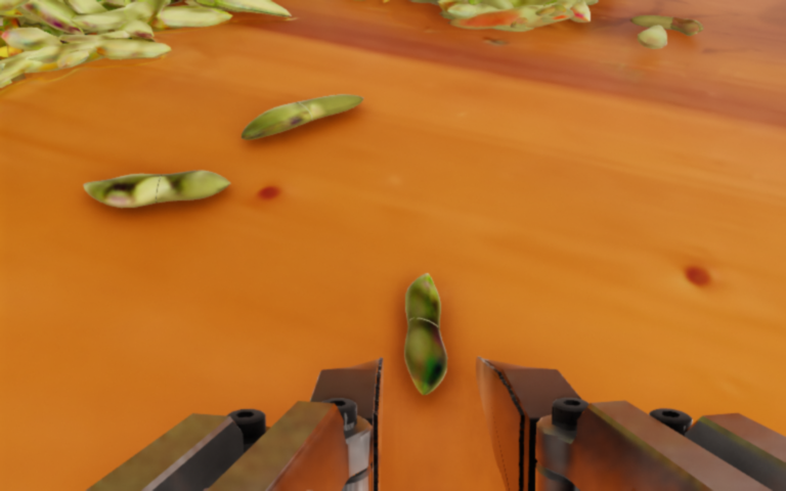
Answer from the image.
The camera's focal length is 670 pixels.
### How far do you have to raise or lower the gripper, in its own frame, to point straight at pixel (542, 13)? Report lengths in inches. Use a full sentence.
The gripper's vertical error to pixel (542, 13), expressed in its own frame, is 4.8 in up.

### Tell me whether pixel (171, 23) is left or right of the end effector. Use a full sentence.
Pixel (171, 23) lies to the gripper's left.

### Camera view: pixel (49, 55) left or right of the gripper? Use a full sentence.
Pixel (49, 55) lies to the gripper's left.

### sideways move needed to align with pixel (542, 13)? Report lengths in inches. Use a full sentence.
To be in line with pixel (542, 13), the fingertips should slide 2.5 in right.

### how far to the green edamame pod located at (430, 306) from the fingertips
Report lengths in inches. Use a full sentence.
The distance from the fingertips to the green edamame pod located at (430, 306) is 0.9 in.

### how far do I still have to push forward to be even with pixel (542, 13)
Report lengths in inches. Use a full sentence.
Pixel (542, 13) lies ahead of the gripper tips, along the gripper axis, by 6.8 in.

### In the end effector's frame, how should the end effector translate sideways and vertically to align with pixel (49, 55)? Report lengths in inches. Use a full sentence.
The sideways and vertical offset from the gripper's axis to pixel (49, 55) is 6.3 in left and 3.9 in up.

